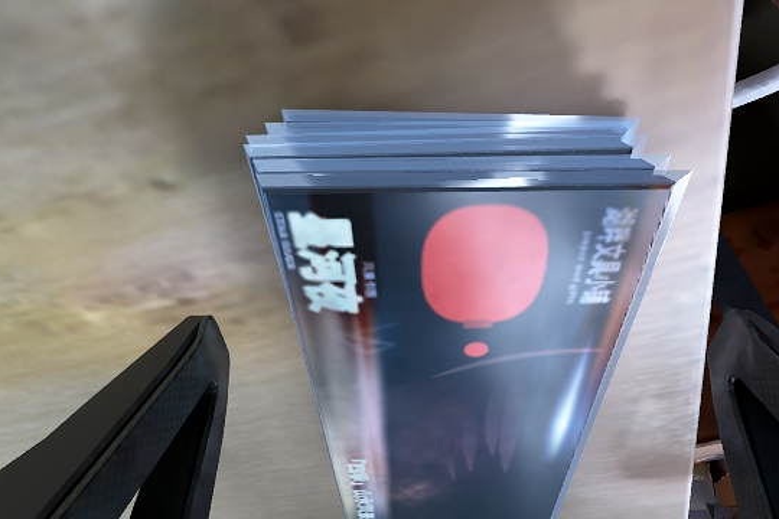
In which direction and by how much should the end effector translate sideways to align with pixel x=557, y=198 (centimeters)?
1.5 centimeters right

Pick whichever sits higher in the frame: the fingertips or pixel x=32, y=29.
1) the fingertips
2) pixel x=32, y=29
2)

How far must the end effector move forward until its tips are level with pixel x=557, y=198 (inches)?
0.5 inches

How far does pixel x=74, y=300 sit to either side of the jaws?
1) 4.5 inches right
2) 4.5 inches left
2)

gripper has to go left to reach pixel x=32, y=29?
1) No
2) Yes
2)

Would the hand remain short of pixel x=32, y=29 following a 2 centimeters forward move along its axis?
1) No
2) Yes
2)

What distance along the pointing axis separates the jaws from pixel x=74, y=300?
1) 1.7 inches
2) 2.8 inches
1)

